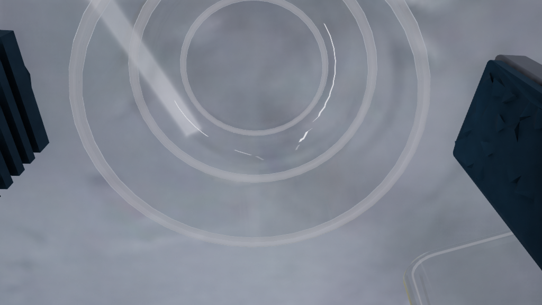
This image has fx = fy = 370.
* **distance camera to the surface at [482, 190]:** 7.2 centimeters
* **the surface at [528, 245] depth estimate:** 5.9 centimeters
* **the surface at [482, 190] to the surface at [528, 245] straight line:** 1.5 centimeters
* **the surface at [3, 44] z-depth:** 6.5 centimeters
